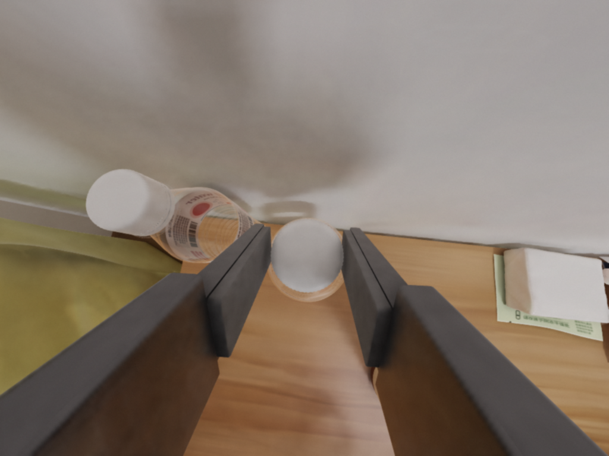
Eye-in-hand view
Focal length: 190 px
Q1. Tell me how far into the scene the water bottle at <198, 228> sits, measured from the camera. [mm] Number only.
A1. 123

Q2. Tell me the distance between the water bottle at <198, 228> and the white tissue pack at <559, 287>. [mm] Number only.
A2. 422

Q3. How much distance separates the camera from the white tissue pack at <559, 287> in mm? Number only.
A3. 242

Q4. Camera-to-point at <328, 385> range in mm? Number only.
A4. 265

